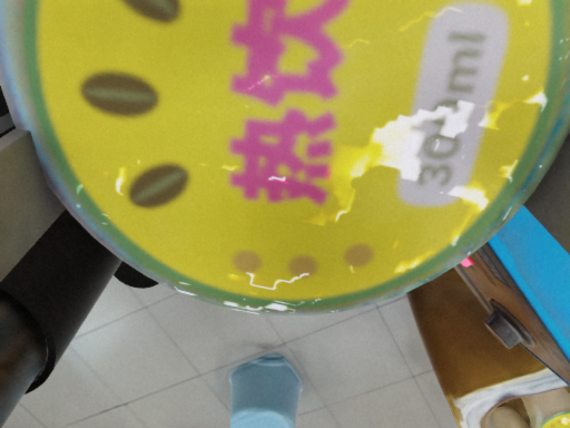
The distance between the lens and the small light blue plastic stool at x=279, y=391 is 159.9 cm.
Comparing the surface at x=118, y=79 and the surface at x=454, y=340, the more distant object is the surface at x=454, y=340.
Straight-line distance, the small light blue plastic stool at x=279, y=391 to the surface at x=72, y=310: 130.0 cm.
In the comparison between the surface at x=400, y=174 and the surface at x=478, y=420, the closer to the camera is the surface at x=400, y=174.
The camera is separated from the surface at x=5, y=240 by 6.8 cm.
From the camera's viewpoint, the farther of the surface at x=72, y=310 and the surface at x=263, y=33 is the surface at x=72, y=310.
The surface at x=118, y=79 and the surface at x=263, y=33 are 2.4 cm apart.
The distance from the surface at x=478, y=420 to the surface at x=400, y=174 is 47.8 cm.
